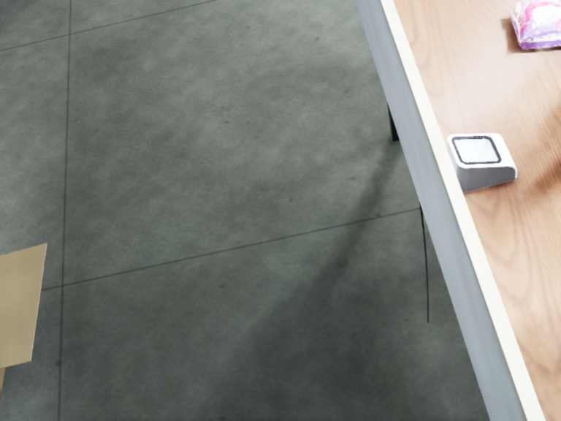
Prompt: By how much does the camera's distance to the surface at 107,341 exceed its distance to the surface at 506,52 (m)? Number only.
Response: 0.62

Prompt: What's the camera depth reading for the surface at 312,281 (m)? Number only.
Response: 2.52

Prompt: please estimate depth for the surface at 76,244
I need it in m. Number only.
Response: 2.76

